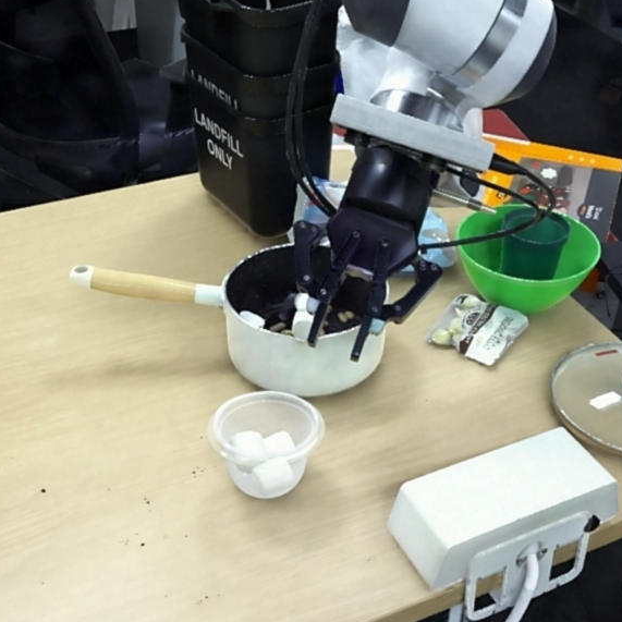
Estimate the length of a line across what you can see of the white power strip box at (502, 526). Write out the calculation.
True size ~ 18.4 cm
Opposite edges: (412, 563), (616, 481)
Size in the image = sqrt((616 - 412)**2 + (563 - 481)**2) = 220 px
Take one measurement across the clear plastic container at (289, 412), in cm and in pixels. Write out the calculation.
True size ~ 9.1 cm
Opposite edges: (216, 411), (305, 465)
Size in the image = sqrt((305 - 216)**2 + (465 - 411)**2) = 104 px
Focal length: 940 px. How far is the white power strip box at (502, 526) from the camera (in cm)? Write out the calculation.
Distance = focal length * true size / size in the image = 940 * 18.4 / 220 = 78.6 cm
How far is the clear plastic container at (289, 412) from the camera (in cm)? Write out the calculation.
Distance = focal length * true size / size in the image = 940 * 9.1 / 104 = 82.2 cm
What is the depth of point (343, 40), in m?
1.521
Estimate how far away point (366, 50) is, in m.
1.498
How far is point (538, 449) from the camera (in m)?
0.811
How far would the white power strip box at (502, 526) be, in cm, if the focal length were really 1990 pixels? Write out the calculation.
Distance = focal length * true size / size in the image = 1990 * 18.4 / 220 = 166.4 cm
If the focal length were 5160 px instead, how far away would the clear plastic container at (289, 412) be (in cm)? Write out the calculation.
Distance = focal length * true size / size in the image = 5160 * 9.1 / 104 = 451.5 cm
